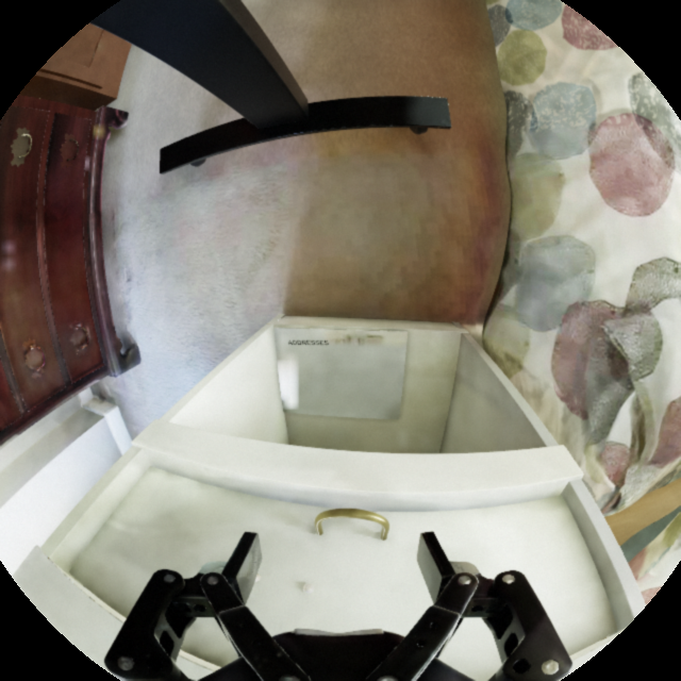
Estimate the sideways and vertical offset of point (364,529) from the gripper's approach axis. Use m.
It's 0.018 metres to the right and 0.028 metres down in the gripper's frame.
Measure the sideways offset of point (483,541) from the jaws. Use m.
0.106 metres to the right, approximately.
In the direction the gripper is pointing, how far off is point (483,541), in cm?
1.9 centimetres ahead.
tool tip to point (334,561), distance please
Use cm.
Approximately 4.3 centimetres.
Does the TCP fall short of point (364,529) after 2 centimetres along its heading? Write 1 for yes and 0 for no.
1
